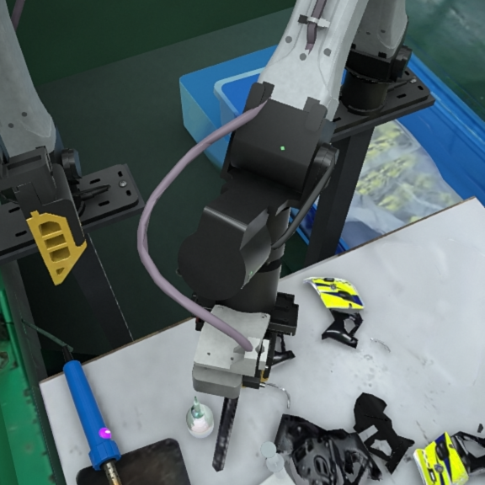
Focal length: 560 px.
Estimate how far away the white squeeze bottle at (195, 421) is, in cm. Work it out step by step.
Actual span ≈ 2.8 cm
Edges: (186, 421), (213, 421)
Span in pixels = 213 − 186 = 27 px
Depth = focal length × actual span ÷ span in pixels = 560 × 2.8 ÷ 27 = 58.1 cm
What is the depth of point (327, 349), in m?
0.639
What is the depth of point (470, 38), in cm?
204.8
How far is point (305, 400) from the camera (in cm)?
60.9
